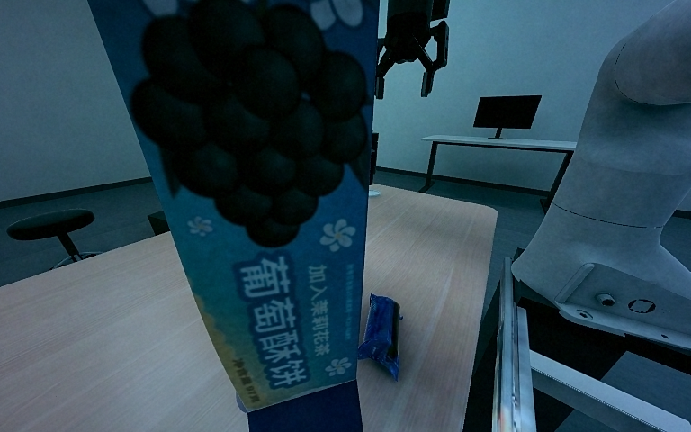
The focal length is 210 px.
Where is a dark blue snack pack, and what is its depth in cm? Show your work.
Position in the image: (387, 352)
Endpoints: (364, 334), (398, 339)
Apparent span = √((398 - 364)² + (339 - 334)²) = 34 px
True span ≈ 4.2 cm
Depth = focal length × true span / apparent span = 210 × 4.2 / 34 = 25.9 cm
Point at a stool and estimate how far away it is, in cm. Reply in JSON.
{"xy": [58, 227], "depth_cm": 121.5}
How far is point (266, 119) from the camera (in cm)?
5.1
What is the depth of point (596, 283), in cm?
29.4
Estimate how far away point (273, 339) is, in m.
0.080
